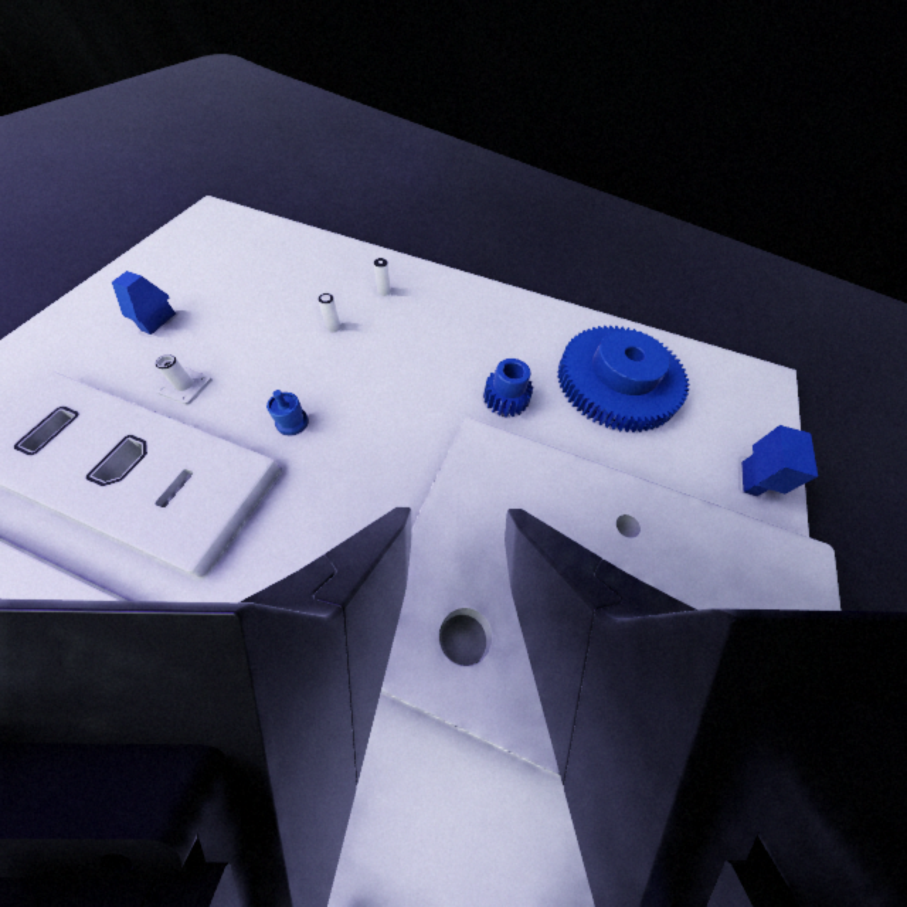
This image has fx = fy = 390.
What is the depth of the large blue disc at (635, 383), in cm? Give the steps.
Real size ≈ 6.1 cm
Edge pixels: (562, 353), (683, 404)
Apparent size = √((683 − 562)² + (404 − 353)²) = 131 px
Distance = focal length × real size / apparent size = 390 × 6.1 / 131 = 18.2 cm
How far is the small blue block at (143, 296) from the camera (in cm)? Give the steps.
Real size ≈ 2.1 cm
Edge pixels: (124, 316), (155, 285)
Apparent size = √((155 − 124)² + (316 − 285)²) = 44 px
Distance = focal length × real size / apparent size = 390 × 2.1 / 44 = 18.6 cm
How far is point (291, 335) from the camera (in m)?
0.21
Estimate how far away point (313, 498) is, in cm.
16.3
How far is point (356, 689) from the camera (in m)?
0.06
